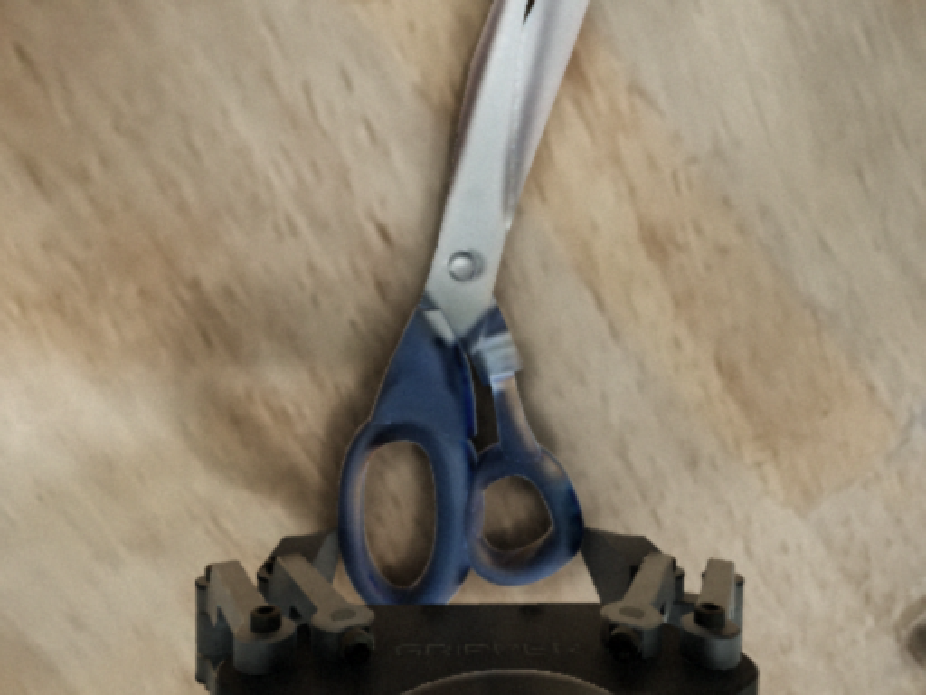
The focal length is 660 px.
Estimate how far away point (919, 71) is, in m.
0.187
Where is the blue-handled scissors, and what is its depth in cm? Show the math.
Position in the image: (438, 384)
Endpoints: (459, 587), (464, 97)
Size in the image = sqrt((464 - 459)**2 + (587 - 97)**2) = 490 px
Actual size ~ 15.0 cm
Distance = focal length * actual size / size in the image = 660 * 15.0 / 490 = 20.2 cm
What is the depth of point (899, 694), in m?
0.254
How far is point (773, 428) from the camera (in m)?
0.218
